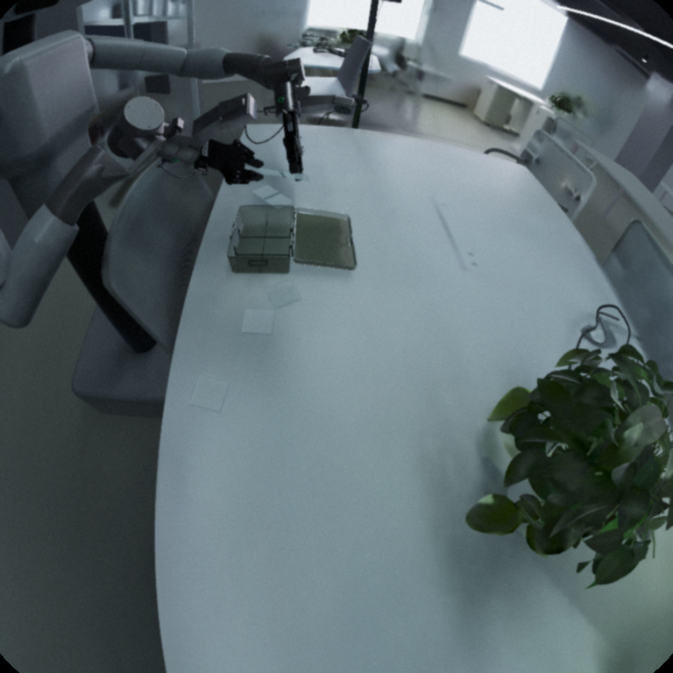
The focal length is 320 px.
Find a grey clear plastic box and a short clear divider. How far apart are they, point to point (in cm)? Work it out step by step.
Grey clear plastic box: pixel (262, 241), depth ≈ 62.4 cm
Short clear divider: pixel (280, 291), depth ≈ 56.0 cm
Difference in the image plane ≈ 12.6 cm
Depth difference = 62.4 - 56.0 = 6.4 cm
Distance = sqrt(difference in the image plane^2 + depth difference^2) = sqrt(12.6^2 + 6.4^2) = 14.1 cm
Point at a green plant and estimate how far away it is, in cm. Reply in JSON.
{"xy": [605, 463], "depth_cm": 18.7}
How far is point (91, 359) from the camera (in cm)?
92.4
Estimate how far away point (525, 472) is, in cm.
24.3
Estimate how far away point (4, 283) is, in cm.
27.9
